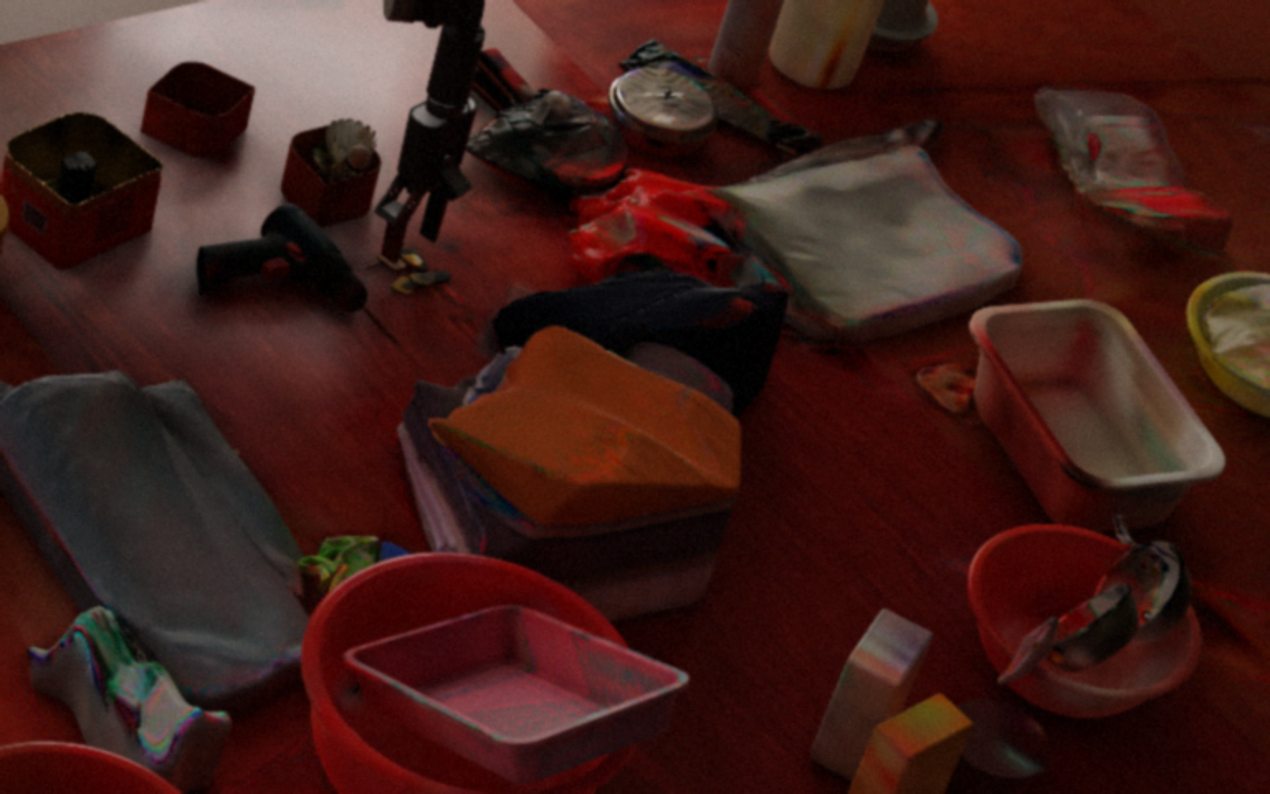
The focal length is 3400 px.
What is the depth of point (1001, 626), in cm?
367.7
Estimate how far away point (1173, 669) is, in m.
3.603
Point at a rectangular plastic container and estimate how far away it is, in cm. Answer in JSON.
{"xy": [1120, 414], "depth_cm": 397.8}
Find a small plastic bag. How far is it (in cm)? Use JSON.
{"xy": [1117, 133], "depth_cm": 438.5}
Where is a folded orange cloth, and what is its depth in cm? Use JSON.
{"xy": [564, 417], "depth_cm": 347.2}
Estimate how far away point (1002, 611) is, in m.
3.683
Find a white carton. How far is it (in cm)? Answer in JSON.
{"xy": [905, 647], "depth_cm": 340.5}
